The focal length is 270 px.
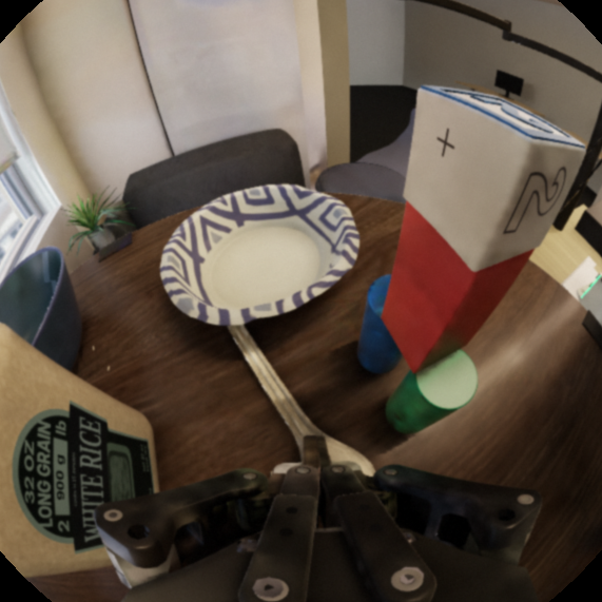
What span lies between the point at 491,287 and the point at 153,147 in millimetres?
1665

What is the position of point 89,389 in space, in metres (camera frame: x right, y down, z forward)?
(-0.102, 0.043, 0.098)

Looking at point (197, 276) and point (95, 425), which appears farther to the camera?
point (197, 276)

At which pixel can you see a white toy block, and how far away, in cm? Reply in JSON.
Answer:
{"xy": [477, 166], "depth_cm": 3.7}

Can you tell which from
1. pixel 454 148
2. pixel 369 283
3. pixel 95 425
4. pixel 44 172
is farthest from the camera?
pixel 44 172

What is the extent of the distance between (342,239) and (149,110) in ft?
4.963

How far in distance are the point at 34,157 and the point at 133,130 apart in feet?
1.865

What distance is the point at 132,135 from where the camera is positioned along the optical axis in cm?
108.1

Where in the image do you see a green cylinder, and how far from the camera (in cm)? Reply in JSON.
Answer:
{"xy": [450, 388], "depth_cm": 9.2}

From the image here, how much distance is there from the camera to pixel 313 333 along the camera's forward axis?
181 mm

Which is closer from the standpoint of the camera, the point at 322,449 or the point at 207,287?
the point at 322,449

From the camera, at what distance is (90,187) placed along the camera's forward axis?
1.174 m

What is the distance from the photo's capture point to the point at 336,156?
1647 mm

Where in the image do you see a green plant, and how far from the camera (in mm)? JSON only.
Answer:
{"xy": [102, 238], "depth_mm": 809}

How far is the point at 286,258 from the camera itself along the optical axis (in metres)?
0.223

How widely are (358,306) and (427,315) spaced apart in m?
0.115

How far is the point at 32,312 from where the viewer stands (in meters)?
0.198

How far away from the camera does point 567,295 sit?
17.1 centimetres

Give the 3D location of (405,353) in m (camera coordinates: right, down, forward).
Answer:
(0.041, 0.021, 0.099)

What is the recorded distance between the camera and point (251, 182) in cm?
123.0
